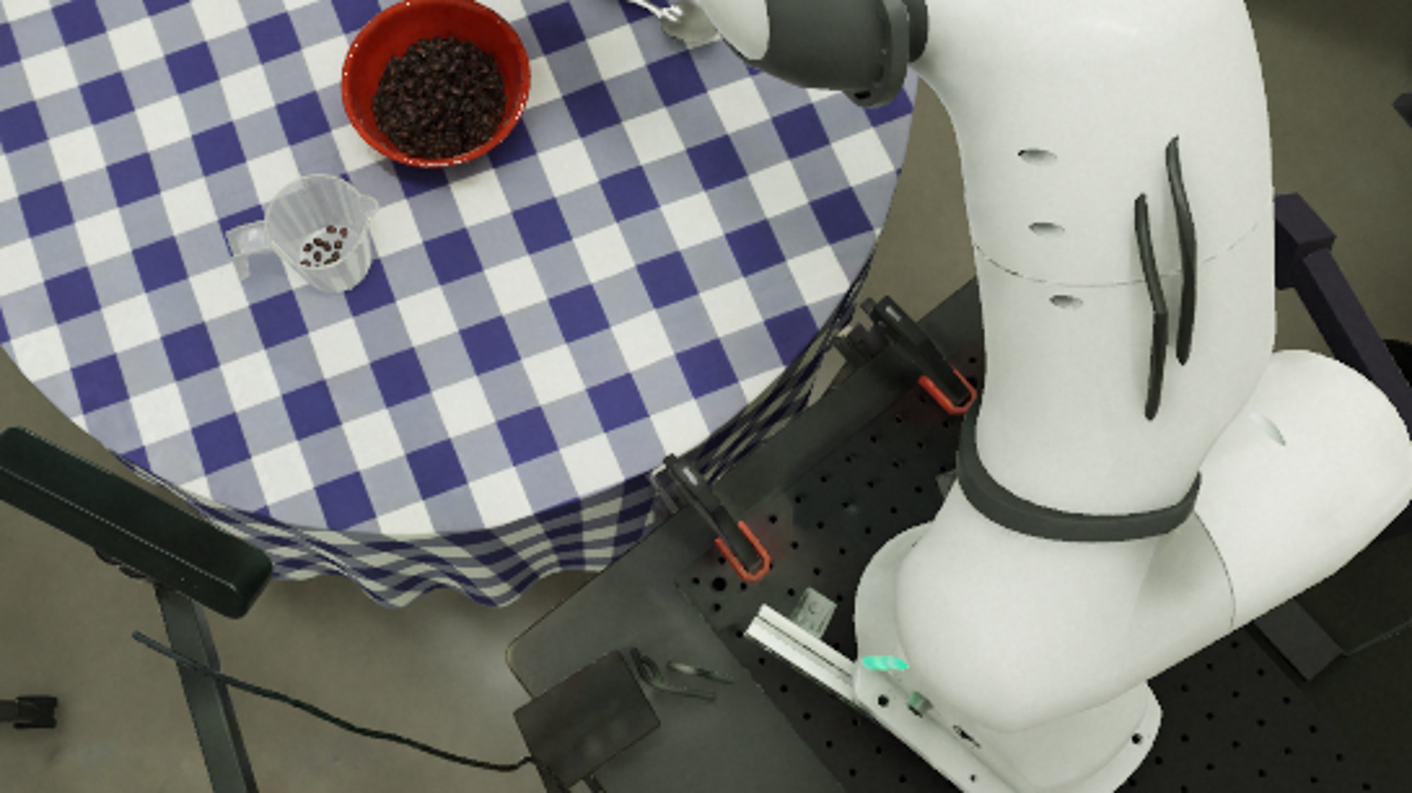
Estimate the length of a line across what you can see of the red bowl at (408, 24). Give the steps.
Actual span ≈ 16.5 cm
Edges: (340, 81), (531, 81)
Span in pixels = 531 - 340 = 191 px
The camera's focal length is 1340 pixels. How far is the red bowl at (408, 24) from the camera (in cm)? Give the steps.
Distance = focal length · actual span / span in pixels = 1340 · 16.5 / 191 = 115.8 cm
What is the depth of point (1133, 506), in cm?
55.3
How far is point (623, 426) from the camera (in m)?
1.128
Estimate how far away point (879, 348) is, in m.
1.083
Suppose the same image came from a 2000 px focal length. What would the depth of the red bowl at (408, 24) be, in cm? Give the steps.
Distance = focal length · actual span / span in pixels = 2000 · 16.5 / 191 = 172.8 cm
